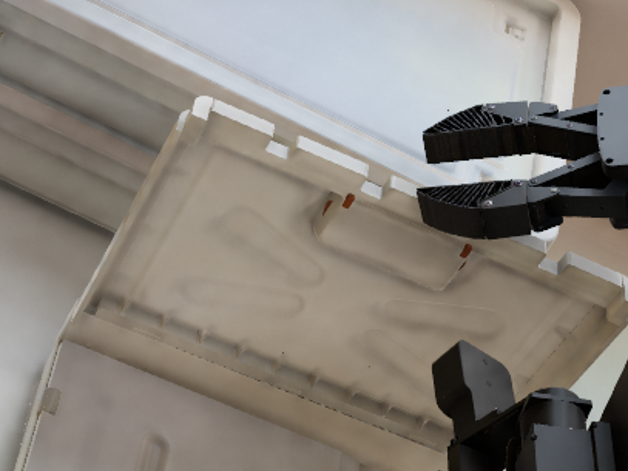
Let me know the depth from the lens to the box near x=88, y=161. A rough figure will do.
1.3 m
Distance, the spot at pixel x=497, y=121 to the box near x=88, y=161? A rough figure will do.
0.4 m
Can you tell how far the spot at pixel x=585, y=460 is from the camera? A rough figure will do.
1.0 m
